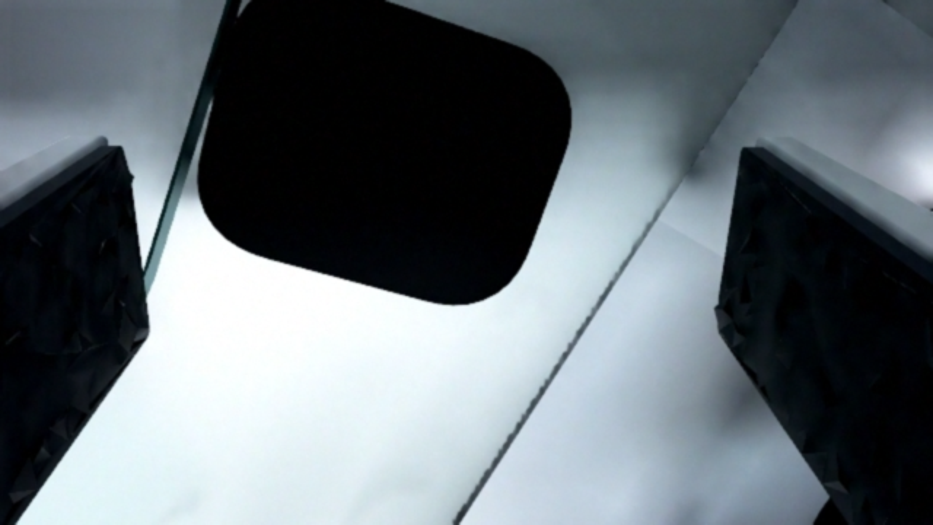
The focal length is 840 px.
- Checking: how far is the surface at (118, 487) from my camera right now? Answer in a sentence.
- The surface at (118, 487) has a depth from the camera of 5.5in.
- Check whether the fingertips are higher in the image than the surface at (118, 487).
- Yes.
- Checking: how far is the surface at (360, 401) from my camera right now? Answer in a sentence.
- The surface at (360, 401) has a depth from the camera of 5.5in.
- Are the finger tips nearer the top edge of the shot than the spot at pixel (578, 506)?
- Yes.
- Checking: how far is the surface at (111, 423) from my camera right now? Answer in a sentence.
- The surface at (111, 423) has a depth from the camera of 5.3in.
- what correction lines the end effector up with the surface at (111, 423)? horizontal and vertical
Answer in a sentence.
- In the wrist camera view, aligning the jaws with the surface at (111, 423) takes a move of 2.1in to the left and 1.7in down.
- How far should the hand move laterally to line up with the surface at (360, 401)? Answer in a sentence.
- Measured left/right from the fingertips, the surface at (360, 401) sits 0.5in to the left.
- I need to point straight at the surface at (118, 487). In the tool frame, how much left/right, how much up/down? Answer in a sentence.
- In the gripper's frame, pointing the fingers straight at the surface at (118, 487) calls for a shift of 2.1in to the left and 2.1in down.
